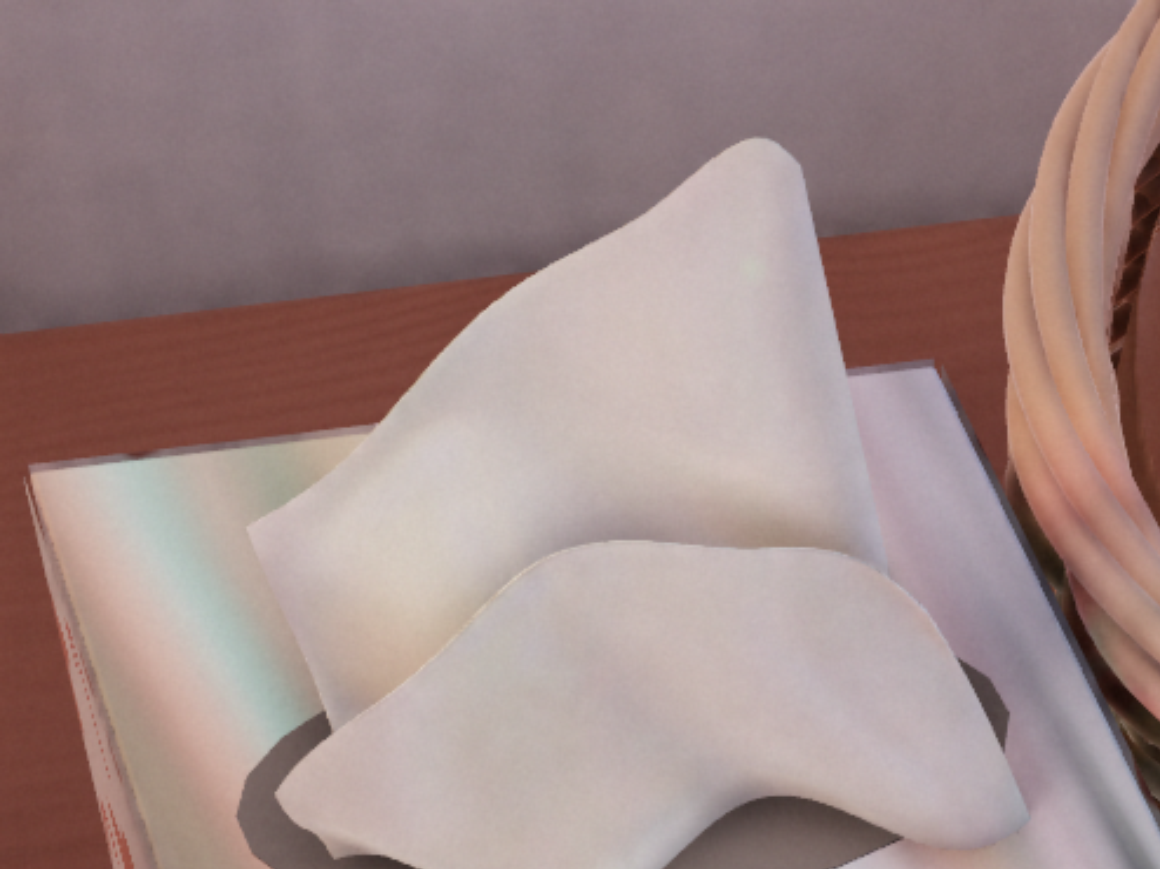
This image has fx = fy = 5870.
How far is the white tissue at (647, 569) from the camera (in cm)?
62.0
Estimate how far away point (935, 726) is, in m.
0.585
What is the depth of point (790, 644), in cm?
57.2
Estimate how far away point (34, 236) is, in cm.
81.2
